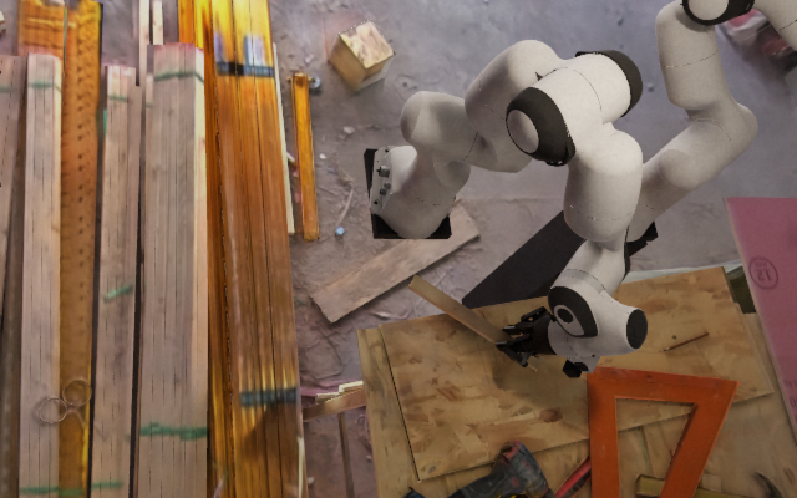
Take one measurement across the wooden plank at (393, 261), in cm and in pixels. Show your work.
Physical size ≈ 10.6 cm
Endpoints: (387, 251), (404, 279)
Size in the image = √((404 − 387)² + (279 − 251)²) = 33 px
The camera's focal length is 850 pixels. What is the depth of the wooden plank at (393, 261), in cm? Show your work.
Distance from the camera = focal length × physical size ÷ size in the image = 850 × 10.6 ÷ 33 = 273.0 cm
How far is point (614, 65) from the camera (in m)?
1.229
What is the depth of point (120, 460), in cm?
218.8
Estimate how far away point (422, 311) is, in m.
2.676
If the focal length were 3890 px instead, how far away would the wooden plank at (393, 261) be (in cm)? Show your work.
Distance from the camera = focal length × physical size ÷ size in the image = 3890 × 10.6 ÷ 33 = 1249.5 cm
